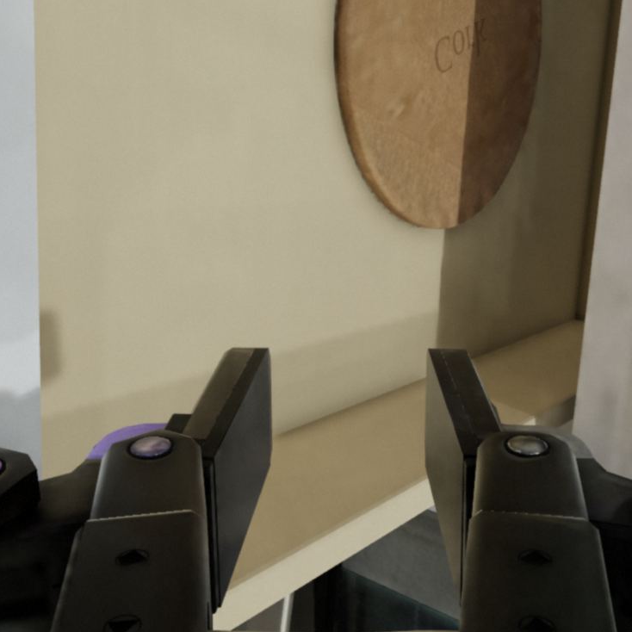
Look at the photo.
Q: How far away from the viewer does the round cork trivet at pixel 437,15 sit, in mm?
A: I'd say 394 millimetres.
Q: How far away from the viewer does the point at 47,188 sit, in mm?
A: I'd say 264 millimetres.
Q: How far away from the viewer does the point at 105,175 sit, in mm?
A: I'd say 279 millimetres.
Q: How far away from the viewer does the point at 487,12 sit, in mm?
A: I'd say 428 millimetres.
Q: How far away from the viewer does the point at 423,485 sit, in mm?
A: I'd say 334 millimetres.
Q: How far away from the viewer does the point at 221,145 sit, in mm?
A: I'd say 316 millimetres.
